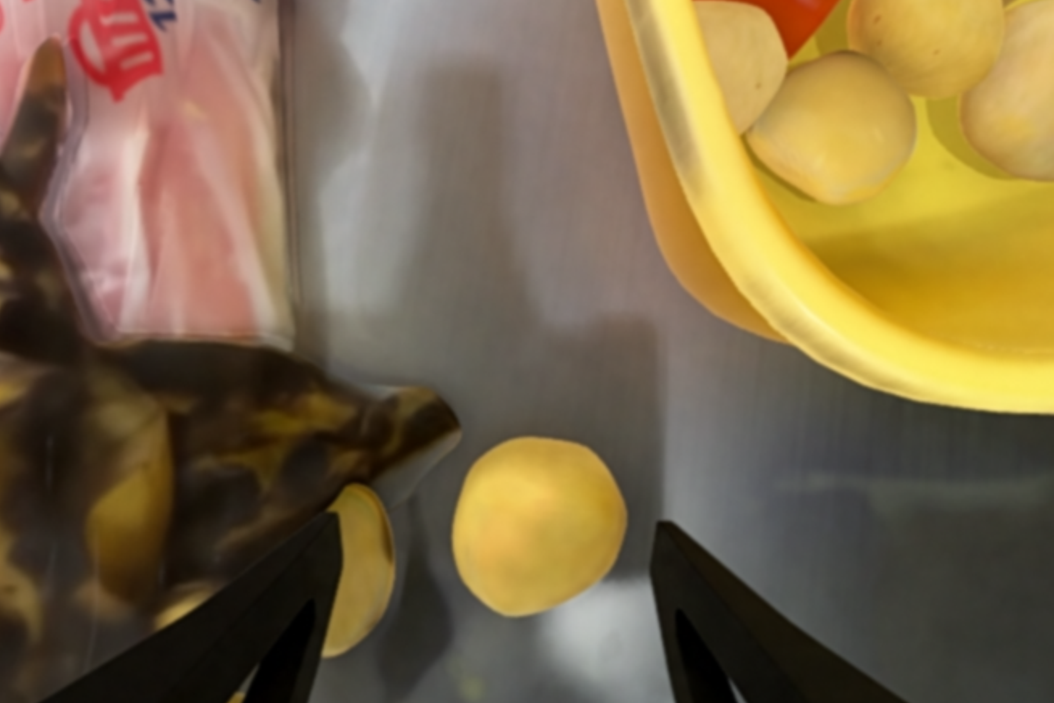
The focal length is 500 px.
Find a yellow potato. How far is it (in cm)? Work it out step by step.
Position in the image: (543, 499)
Edge pixels: (456, 561), (615, 482)
Size in the image = √((615 − 456)² + (561 − 482)²) = 178 px
Physical size ≈ 4.5 cm
Depth = focal length × physical size / size in the image = 500 × 4.5 / 178 = 12.6 cm
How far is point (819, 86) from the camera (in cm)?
13.8
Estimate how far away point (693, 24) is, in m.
0.064
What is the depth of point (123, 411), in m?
0.124
